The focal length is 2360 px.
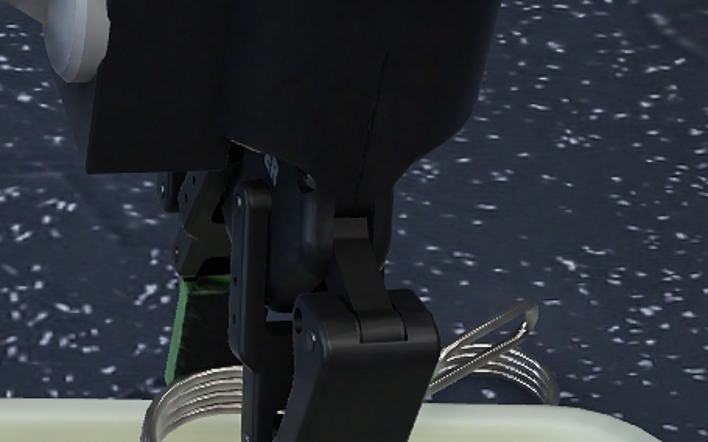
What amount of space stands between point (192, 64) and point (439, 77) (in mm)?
53

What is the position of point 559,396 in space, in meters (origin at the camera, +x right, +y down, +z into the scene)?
(0.081, 0.069, 0.929)

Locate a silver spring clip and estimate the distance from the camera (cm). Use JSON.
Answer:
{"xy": [209, 391], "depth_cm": 62.7}

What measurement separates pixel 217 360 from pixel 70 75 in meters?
0.146

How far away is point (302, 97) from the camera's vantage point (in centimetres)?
50.0

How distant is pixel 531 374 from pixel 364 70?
1.534 feet

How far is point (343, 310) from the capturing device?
507 millimetres

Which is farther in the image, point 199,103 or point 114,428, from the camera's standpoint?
point 114,428

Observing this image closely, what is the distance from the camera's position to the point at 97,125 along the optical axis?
0.503 meters

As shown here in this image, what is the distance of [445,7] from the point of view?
49.4cm

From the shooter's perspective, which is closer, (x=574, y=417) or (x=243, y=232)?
(x=243, y=232)

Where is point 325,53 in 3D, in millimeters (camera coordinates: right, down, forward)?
(-6, -35, 493)

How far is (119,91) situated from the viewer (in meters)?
0.500

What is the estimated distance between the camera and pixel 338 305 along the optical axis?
508 mm

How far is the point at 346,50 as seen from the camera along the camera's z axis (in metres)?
0.492

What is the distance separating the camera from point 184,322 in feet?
2.016

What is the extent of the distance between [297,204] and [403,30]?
5.1 centimetres

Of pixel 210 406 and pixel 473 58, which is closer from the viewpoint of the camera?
pixel 473 58
